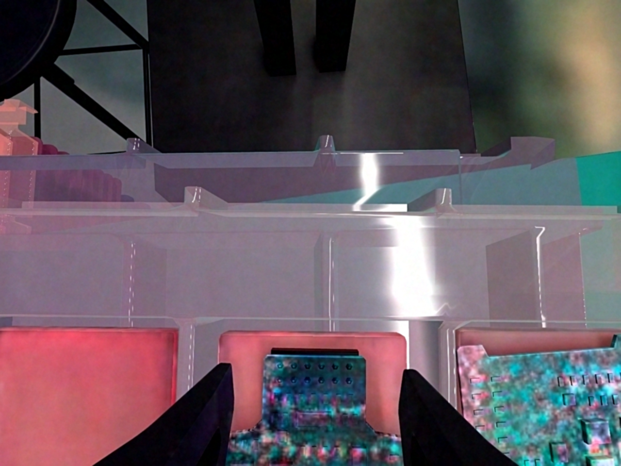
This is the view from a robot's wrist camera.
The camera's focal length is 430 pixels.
<question>Hey, which is nearer the camera, the spot at pixel (15, 456) or the spot at pixel (461, 446)?</question>
<answer>spot at pixel (461, 446)</answer>
<question>Camera-to-spot at pixel (269, 433) range? (Unit: millimeters) Just the number.</question>
<answer>123</answer>
<question>Which has more distance from the camera: the spot at pixel (444, 146) or the spot at pixel (559, 374)?</question>
<answer>spot at pixel (444, 146)</answer>
<question>From the camera, how far is the spot at pixel (135, 420)? (Unit: millimeters) Just the number.</question>
<answer>131</answer>
<question>Tell me the distance from the camera to the spot at pixel (270, 375). (Unit: millimeters) Just the number.</question>
<answer>125</answer>
